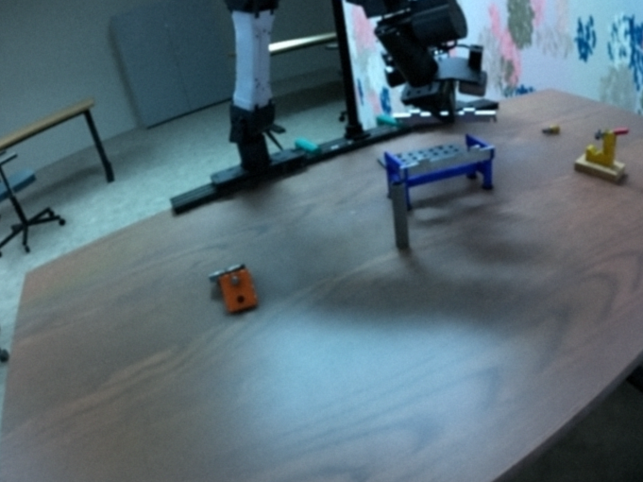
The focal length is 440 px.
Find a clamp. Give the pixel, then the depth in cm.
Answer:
(604, 159), 72.7 cm

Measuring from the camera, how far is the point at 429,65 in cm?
61.2

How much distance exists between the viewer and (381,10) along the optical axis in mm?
554

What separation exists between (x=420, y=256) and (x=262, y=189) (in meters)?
0.41

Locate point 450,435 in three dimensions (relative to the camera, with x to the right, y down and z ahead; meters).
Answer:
(0.120, 0.174, 0.366)

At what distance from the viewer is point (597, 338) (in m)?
0.42

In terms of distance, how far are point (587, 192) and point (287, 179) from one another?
59.2 cm

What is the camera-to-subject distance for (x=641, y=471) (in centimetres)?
87.5

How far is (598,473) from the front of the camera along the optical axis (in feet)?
3.00

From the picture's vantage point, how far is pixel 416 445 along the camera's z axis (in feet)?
1.19

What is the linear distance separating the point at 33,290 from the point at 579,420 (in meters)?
0.90

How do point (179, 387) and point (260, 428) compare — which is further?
point (179, 387)

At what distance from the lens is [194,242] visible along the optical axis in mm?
758

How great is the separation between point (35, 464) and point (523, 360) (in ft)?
1.83

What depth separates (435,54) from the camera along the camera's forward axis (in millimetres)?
754

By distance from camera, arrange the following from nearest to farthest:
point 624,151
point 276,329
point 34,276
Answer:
point 276,329
point 34,276
point 624,151

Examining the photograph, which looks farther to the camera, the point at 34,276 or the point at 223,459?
the point at 34,276

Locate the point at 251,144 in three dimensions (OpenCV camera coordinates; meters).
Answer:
(-0.140, -0.198, 0.883)
